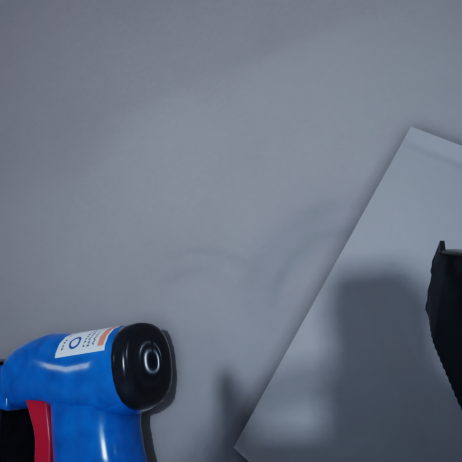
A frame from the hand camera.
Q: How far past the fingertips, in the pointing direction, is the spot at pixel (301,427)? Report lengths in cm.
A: 9.3 centimetres.
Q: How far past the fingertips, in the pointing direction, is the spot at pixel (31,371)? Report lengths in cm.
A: 14.3 centimetres.
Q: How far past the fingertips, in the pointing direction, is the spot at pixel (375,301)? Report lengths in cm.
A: 11.0 centimetres.
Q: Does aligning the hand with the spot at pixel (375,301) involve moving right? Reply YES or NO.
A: YES.
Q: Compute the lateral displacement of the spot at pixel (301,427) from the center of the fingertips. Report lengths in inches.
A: Right by 1.4 inches.
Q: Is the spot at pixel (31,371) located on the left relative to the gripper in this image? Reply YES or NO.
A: YES.
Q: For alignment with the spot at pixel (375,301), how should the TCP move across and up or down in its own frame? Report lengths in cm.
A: Right by 6.6 centimetres, then down by 6.3 centimetres.
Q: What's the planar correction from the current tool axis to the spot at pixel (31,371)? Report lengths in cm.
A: Left by 10.1 centimetres, then down by 12.4 centimetres.
